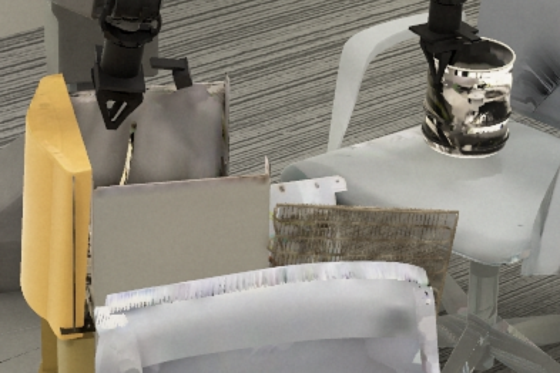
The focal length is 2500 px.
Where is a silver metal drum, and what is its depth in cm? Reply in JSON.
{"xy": [450, 106], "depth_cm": 430.7}
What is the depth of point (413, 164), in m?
4.417
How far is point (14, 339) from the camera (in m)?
4.247
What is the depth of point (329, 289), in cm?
319.5
